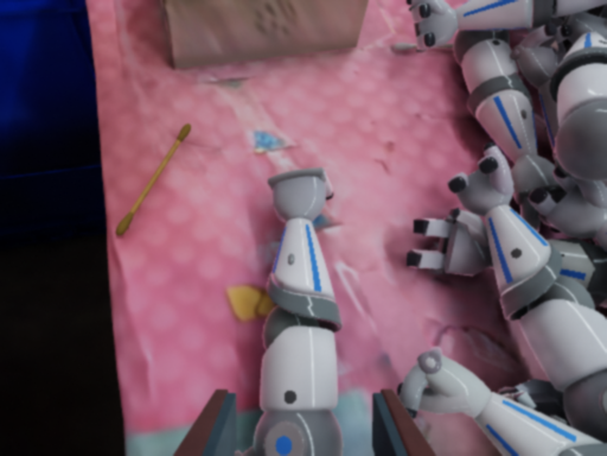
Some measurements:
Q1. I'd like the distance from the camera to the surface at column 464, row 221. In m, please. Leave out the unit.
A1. 0.215

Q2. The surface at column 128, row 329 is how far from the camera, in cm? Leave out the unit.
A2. 20.4

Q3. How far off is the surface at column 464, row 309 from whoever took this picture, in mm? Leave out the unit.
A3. 226

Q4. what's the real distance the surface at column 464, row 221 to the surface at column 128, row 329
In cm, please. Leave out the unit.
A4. 16.6

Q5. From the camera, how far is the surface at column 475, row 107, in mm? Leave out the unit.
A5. 270

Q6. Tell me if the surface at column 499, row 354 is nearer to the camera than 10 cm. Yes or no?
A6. no

